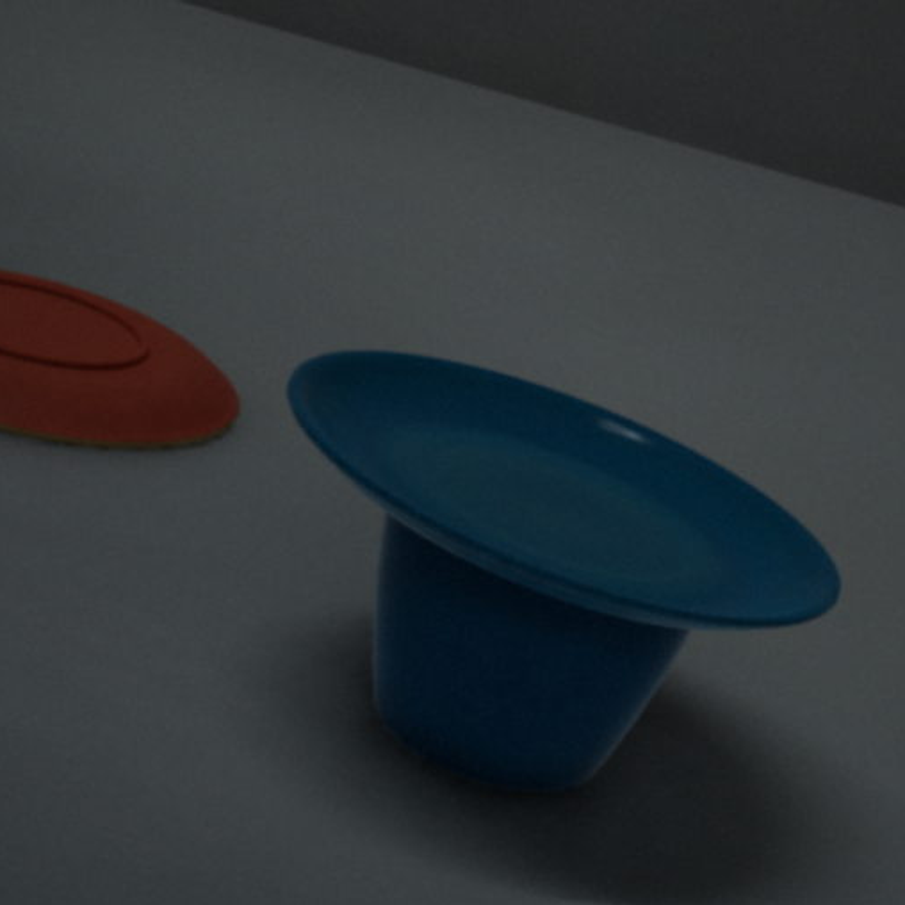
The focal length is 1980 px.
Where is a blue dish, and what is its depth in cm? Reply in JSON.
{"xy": [652, 497], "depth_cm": 36.2}
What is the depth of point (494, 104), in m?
0.96
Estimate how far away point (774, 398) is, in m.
0.63
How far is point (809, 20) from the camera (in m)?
1.02
